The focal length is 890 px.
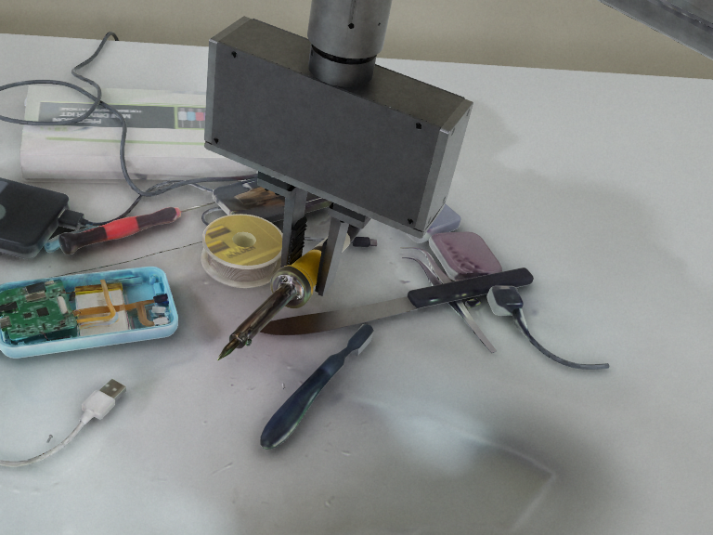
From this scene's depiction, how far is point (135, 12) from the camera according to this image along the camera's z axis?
1005 mm

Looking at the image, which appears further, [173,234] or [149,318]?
[173,234]

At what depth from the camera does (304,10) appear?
1.042 metres

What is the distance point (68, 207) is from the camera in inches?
27.71

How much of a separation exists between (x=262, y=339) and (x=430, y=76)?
17.55 inches

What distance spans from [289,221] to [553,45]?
640 millimetres

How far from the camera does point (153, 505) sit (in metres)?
0.528

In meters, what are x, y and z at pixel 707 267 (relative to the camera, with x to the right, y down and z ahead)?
(0.312, 0.000, 0.792)

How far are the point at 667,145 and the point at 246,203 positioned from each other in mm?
477

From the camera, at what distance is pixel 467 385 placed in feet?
2.100

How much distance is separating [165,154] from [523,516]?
1.345 ft

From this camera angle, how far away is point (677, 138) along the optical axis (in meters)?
0.956

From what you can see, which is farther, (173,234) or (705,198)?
(705,198)

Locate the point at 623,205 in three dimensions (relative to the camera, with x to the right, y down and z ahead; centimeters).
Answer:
(25.3, -5.9, 84.4)

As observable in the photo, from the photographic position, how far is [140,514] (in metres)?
0.523

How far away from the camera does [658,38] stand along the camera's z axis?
3.809ft

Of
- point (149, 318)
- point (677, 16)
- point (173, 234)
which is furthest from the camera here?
point (173, 234)
